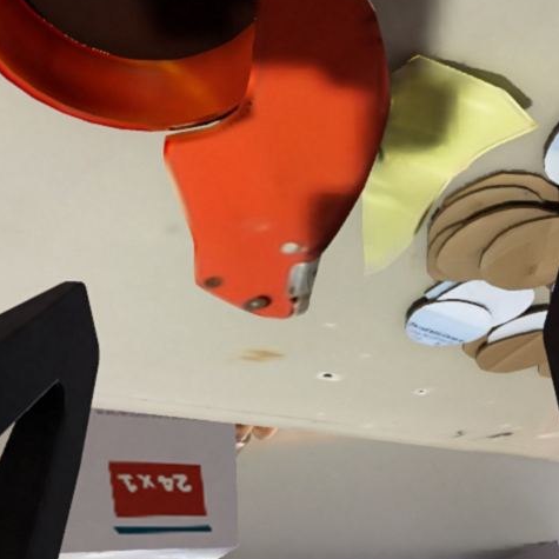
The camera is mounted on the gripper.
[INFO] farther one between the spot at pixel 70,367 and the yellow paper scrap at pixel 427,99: yellow paper scrap at pixel 427,99
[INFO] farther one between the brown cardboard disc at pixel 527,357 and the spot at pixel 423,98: brown cardboard disc at pixel 527,357
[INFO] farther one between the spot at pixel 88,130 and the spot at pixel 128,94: spot at pixel 88,130
